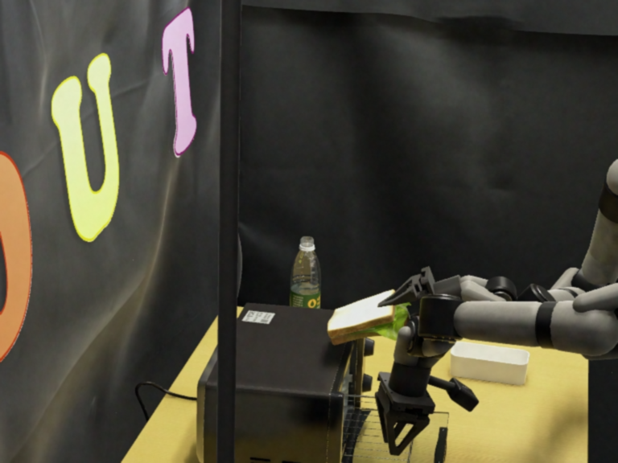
**Question:** How far away from the viewer does the black oven power cord at (164, 390) sit? Round it.
**Answer:** Maybe 2.6 metres.

**Question:** please estimate depth for pixel (265, 297)
Round it.
**Answer:** I'd say 3.5 metres.

**Question:** Of the two, the white oblong tray at (461, 363) and pixel (340, 182), which is closest to the camera?
**Answer:** The white oblong tray at (461, 363).

**Question:** Calculate the distance from the white oblong tray at (461, 363) to pixel (121, 419). Round it.
**Answer:** It comes to 0.7 metres.

**Question:** Is the separation between the clear water bottle at (309, 274) and the camera under 6.2 metres?
**Answer:** Yes.

**Question:** What depth would a depth sensor at the camera report for pixel (121, 419)? Round it.
**Answer:** Pixel (121, 419) sits about 2.8 metres away.

